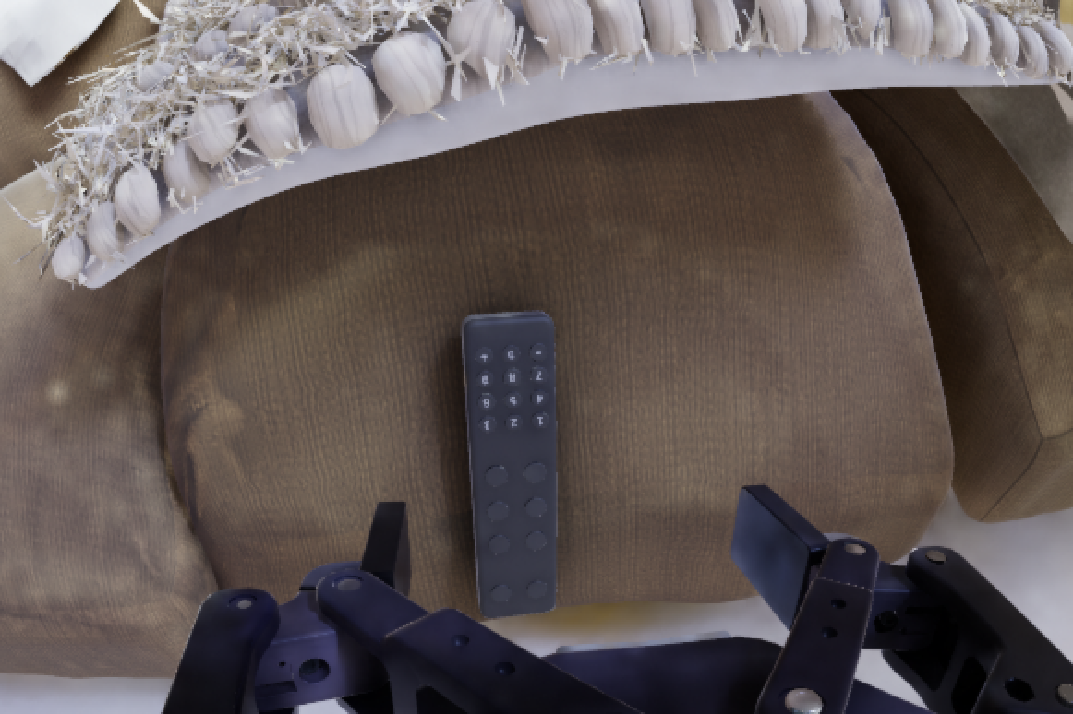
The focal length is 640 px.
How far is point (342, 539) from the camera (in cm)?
35.5
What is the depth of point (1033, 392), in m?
0.33
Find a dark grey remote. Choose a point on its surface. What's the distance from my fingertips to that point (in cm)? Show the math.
Where the fingertips would meet: pixel (569, 508), depth ≈ 17.0 cm
Dark grey remote: pixel (501, 469), depth ≈ 32.0 cm
Ahead = object depth - fingertip depth = 32.0 - 17.0 = 15.0 cm
Right of the fingertips ≈ -1.0 cm
Down from the fingertips ≈ -0.2 cm
Distance = sqrt(ahead^2 + right^2 + down^2) = sqrt(15.0^2 + (-1.0)^2 + (-0.2)^2) = 15.0 cm
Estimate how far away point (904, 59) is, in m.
0.18
